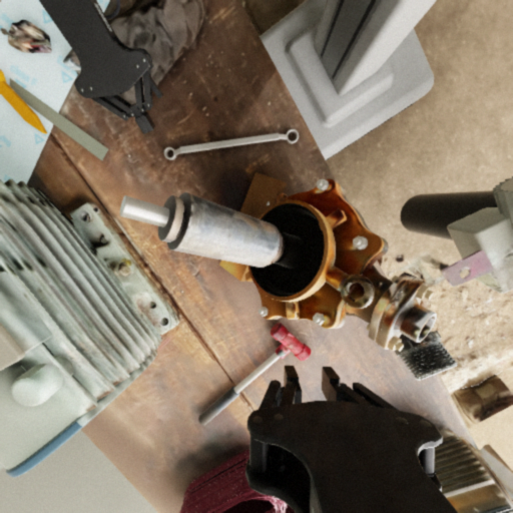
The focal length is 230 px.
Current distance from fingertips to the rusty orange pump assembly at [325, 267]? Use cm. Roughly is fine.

11 centimeters.

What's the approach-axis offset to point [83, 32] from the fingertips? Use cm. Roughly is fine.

5 centimeters.

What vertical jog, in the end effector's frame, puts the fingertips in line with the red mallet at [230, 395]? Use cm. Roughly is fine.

Down by 19 centimeters.

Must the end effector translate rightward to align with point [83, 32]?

No.

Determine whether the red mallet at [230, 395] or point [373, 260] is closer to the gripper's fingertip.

Point [373, 260].

